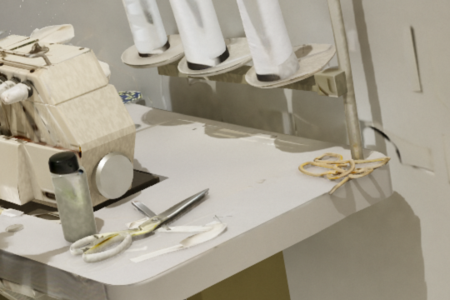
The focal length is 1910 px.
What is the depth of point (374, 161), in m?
2.622
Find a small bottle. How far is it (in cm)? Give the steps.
Position in the image: (73, 229)
Edge pixels: (57, 207), (91, 200)
Apparent span = √((91 - 57)² + (207 - 200)²) = 35 px
Physical span ≈ 4.6 cm
Distance from the camera = focal length × physical span / apparent span = 1910 × 4.6 / 35 = 251.0 cm
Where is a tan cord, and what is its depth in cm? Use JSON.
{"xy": [351, 171], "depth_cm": 257.7}
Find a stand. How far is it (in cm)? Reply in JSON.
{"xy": [313, 55], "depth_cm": 267.6}
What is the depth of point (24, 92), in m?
2.598
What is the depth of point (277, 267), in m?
2.767
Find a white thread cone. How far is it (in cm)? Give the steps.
Position in the image: (197, 27)
Edge pixels: (180, 36), (219, 25)
Apparent span = √((219 - 180)² + (36 - 25)²) = 41 px
Physical span ≈ 5.8 cm
Distance from the camera = focal length × physical span / apparent span = 1910 × 5.8 / 41 = 270.2 cm
